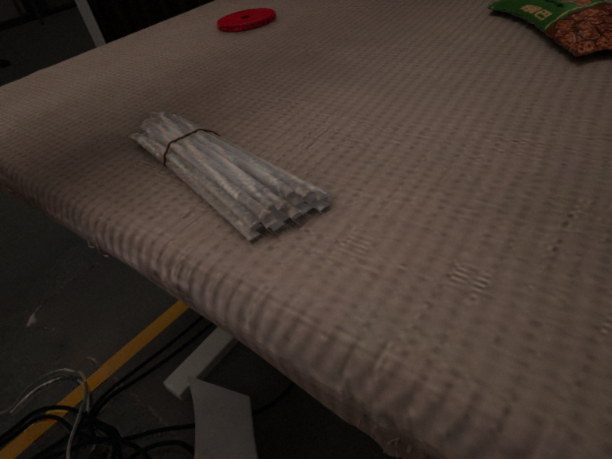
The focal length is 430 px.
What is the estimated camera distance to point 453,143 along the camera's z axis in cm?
33.1

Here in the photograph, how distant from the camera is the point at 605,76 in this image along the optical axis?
376mm

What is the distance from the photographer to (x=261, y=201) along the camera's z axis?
27.8 cm

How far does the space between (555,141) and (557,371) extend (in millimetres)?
196

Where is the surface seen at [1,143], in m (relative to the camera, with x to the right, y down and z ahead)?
(-0.333, -0.095, 0.468)

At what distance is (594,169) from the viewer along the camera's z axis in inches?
11.03

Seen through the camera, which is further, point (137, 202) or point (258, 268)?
point (137, 202)

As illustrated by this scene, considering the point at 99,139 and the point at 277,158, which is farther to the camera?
the point at 99,139

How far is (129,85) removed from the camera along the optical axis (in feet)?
1.812

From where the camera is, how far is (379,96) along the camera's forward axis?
1.363ft

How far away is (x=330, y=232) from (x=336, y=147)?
10.6 cm

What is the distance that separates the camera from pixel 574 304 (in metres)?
0.205

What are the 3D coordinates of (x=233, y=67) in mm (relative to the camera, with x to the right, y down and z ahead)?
(-92, -207, 546)

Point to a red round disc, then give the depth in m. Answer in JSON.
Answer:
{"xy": [238, 22], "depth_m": 0.680}

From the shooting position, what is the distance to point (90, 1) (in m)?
0.980

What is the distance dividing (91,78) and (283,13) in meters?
0.329

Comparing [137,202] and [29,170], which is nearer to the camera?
[137,202]

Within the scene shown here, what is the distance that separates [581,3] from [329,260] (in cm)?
45.1
